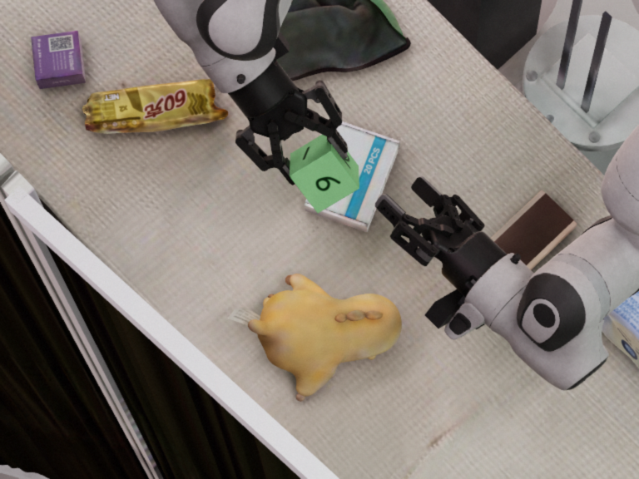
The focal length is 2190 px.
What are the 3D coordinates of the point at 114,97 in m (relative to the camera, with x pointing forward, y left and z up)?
(3.030, 0.284, 0.197)

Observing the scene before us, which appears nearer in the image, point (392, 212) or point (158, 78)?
point (392, 212)

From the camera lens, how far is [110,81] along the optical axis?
3.08 meters

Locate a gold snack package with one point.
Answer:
[108,111]

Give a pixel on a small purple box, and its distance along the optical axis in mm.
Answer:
(64, 66), 3046 mm

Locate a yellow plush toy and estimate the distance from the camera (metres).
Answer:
(304,323), 2.855 metres

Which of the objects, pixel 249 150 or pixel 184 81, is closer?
pixel 249 150

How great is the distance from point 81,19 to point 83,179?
0.24 m

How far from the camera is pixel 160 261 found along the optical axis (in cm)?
299.4

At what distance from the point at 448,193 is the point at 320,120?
10.78 inches

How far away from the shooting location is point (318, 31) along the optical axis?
304.3 centimetres

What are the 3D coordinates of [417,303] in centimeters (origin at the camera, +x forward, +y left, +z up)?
(296.6, -13.3, -8.6)

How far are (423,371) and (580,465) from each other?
0.24 m

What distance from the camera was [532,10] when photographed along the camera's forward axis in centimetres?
358.8

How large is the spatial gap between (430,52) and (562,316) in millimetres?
609

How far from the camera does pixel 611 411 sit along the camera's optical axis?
291.3 cm

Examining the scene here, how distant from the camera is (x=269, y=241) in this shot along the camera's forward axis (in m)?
3.00

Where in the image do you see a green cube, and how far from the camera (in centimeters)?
(325, 187), 282.3 centimeters

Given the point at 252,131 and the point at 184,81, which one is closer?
the point at 252,131

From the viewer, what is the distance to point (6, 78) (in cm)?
308.2

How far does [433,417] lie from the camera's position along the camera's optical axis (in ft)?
9.57
